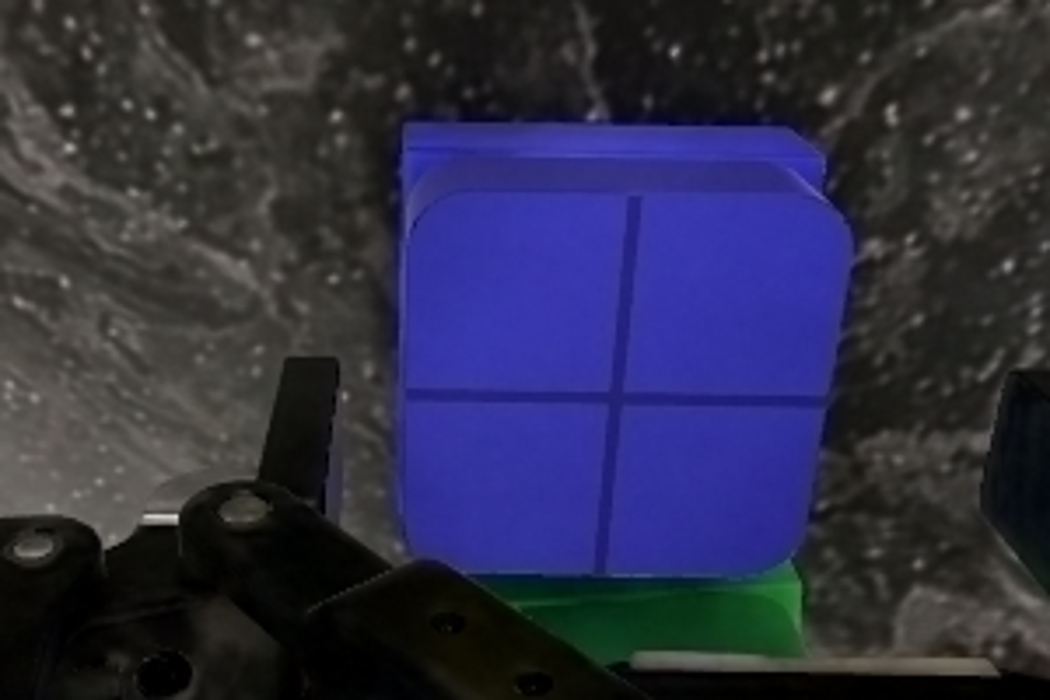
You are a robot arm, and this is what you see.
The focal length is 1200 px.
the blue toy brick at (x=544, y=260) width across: 6 centimeters
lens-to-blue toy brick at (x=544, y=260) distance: 16 centimeters
